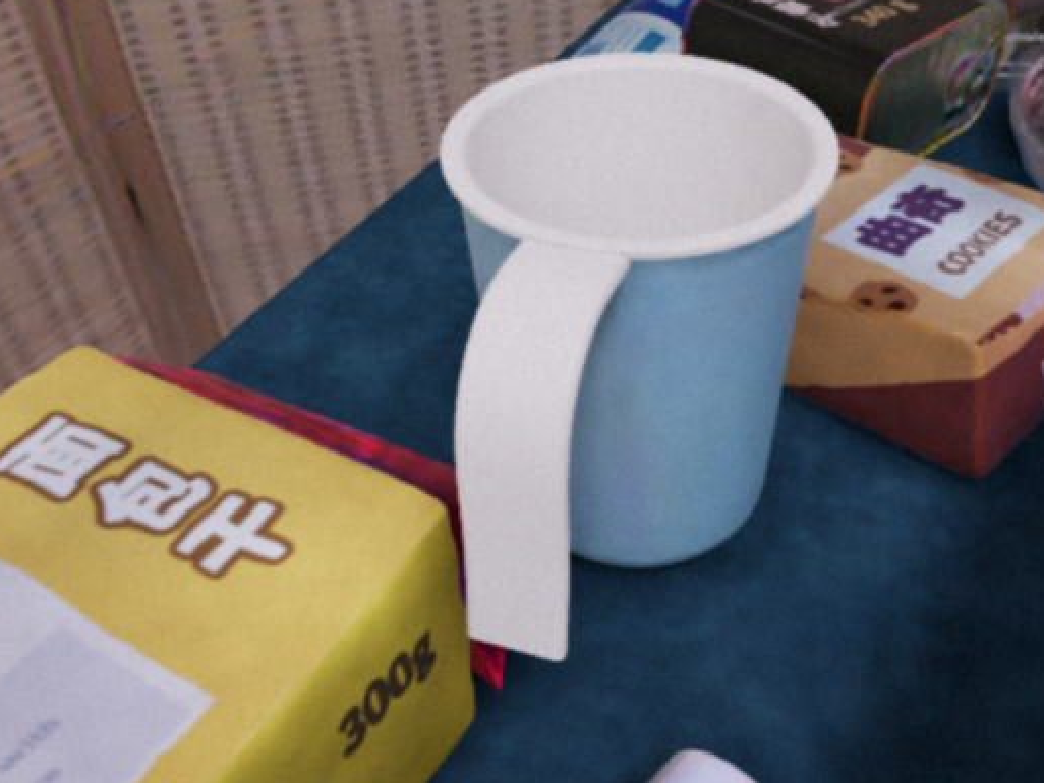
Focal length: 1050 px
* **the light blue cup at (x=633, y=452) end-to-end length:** 11.9 cm
